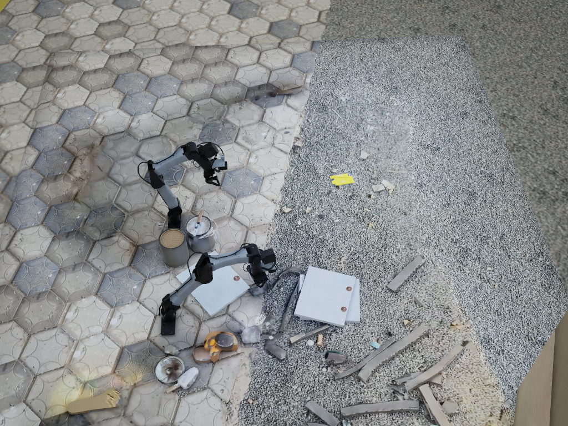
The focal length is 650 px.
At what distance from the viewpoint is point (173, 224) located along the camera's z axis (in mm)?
3634

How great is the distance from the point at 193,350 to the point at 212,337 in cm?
10.7

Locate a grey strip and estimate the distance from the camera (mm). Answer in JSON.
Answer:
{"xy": [416, 262], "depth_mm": 3466}

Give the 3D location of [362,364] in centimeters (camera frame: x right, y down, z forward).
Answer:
(37.2, 71.9, 308.8)

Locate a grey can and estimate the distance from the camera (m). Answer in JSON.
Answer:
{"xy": [170, 259], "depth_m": 3.425}

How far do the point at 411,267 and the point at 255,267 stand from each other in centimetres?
86.8

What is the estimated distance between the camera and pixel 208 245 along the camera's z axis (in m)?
3.497

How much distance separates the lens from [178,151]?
10.787 feet

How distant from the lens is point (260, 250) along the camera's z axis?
10.325 feet

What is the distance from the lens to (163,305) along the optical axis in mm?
3173

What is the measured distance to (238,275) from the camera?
11.199 ft

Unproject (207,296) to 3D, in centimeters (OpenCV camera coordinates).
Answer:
(-39.1, 42.8, 333.8)

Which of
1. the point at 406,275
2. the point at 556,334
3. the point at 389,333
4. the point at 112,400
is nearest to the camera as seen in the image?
the point at 556,334

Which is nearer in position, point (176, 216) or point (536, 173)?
point (176, 216)

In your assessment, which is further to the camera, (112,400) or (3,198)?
(3,198)

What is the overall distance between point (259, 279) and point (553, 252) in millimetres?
1637

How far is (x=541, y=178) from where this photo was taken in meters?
3.910

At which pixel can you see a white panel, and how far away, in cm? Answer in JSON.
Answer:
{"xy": [328, 303], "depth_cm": 328.2}

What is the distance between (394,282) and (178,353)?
3.778 feet

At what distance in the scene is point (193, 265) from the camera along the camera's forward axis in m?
3.457
